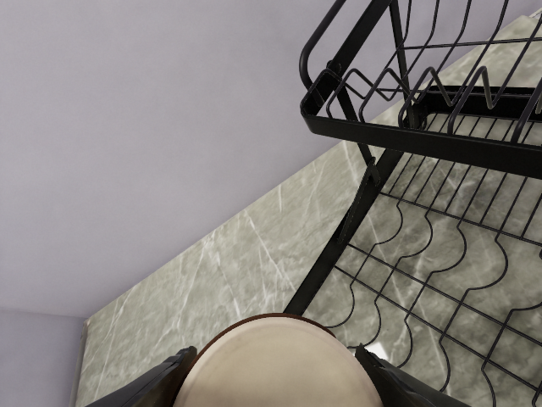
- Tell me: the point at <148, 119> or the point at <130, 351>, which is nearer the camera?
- The point at <148, 119>
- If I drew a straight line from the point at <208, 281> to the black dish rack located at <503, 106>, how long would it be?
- ~53.0 cm
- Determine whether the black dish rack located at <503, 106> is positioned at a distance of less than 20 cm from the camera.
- No
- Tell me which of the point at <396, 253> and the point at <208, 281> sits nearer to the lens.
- The point at <396, 253>
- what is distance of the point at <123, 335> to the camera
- ~55.3 cm
